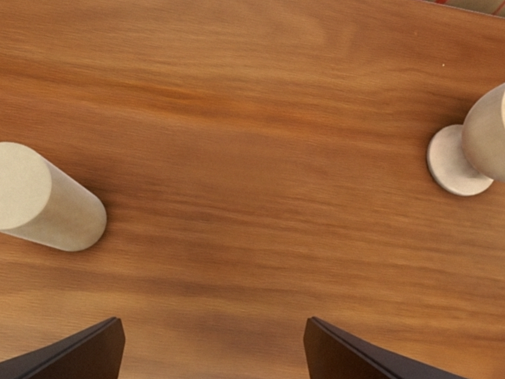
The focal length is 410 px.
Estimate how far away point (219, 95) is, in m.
0.224
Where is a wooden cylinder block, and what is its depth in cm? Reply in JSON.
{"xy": [18, 182], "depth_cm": 14.3}
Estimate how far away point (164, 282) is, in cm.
20.3
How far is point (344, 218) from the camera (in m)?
0.221
